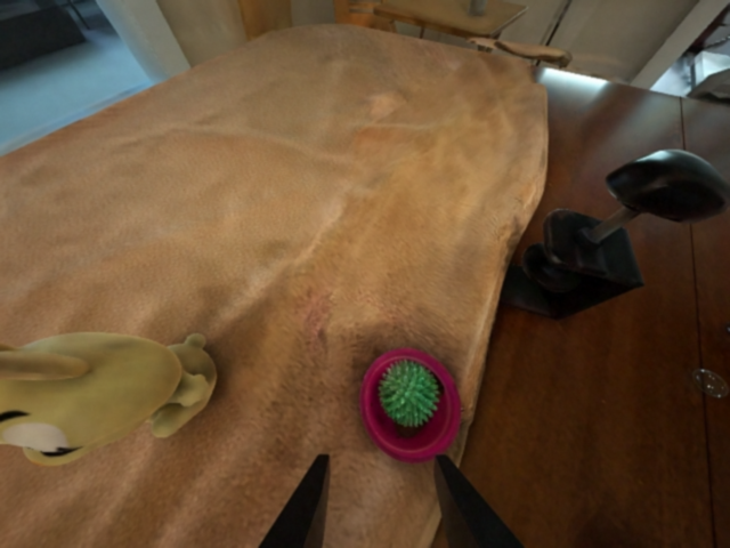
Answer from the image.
the green spiky ball at pixel [415, 387] → the bunny toy at pixel [46, 418] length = 15 cm
the green spiky ball at pixel [415, 387] vs the black clamp at pixel [554, 275] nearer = the green spiky ball
farther target (the bunny toy at pixel [46, 418], pixel [284, 191]) = pixel [284, 191]
depth of pixel [270, 218] = 25 cm
